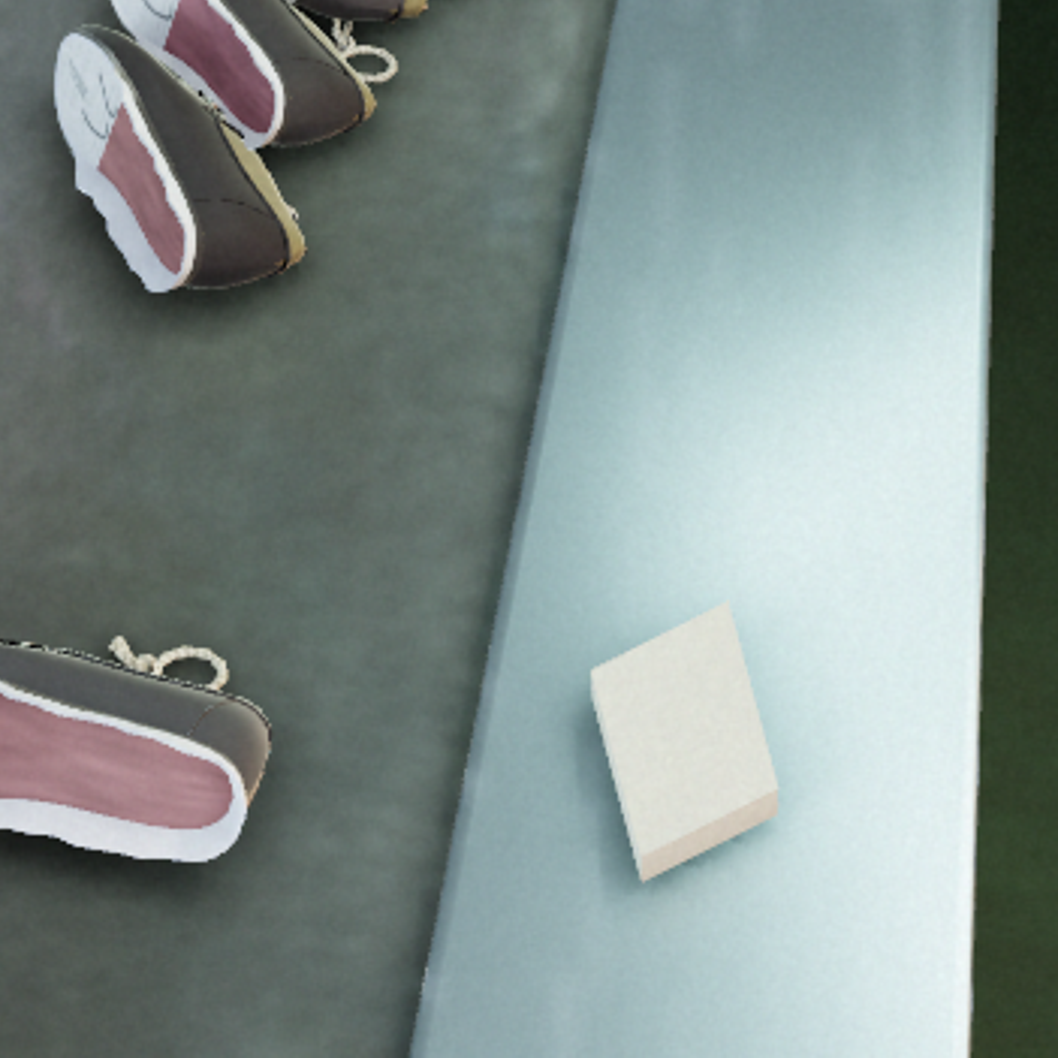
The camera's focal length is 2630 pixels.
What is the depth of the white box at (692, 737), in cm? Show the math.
Actual size ≈ 7.1 cm
Edge pixels: (609, 761), (758, 720)
Size in pixels = √((758 - 609)² + (761 - 720)²) = 155 px
Depth = focal length · actual size / size in pixels = 2630 · 7.1 / 155 = 120.5 cm
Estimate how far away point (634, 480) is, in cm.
134.6
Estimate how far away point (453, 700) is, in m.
1.286
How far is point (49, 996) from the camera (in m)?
1.189
